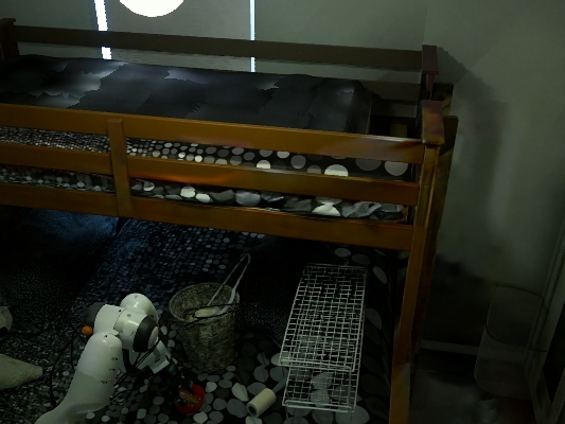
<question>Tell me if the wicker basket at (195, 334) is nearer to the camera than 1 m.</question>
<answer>no</answer>
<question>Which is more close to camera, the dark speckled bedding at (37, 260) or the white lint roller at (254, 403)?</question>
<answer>the white lint roller</answer>
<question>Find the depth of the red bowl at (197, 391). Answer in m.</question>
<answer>2.34 m</answer>
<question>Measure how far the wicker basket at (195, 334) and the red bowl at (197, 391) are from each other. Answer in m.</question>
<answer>0.22 m</answer>
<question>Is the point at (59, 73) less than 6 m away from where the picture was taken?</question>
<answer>yes</answer>
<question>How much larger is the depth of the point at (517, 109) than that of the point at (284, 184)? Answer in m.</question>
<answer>0.82 m</answer>
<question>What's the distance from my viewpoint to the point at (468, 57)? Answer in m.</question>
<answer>2.78 m</answer>
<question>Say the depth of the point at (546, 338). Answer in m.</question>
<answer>3.19 m</answer>
